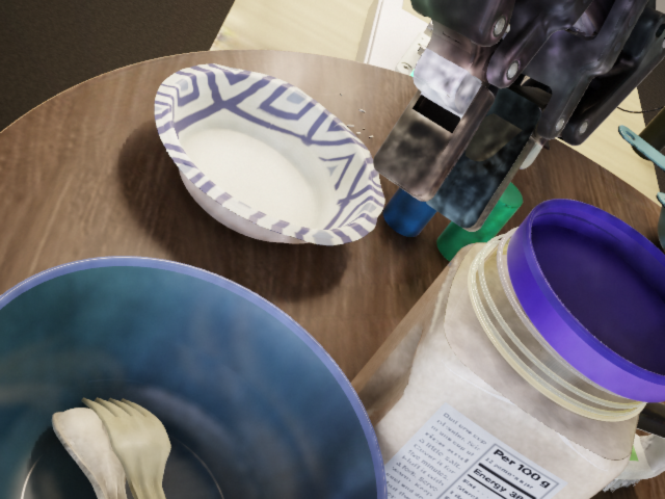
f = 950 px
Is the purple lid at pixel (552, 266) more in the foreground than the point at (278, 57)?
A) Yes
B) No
A) Yes

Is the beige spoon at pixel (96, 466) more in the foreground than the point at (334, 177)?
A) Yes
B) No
A) Yes

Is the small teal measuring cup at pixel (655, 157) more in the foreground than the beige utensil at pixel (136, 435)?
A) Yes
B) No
B) No

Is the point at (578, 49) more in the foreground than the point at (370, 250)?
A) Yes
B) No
A) Yes

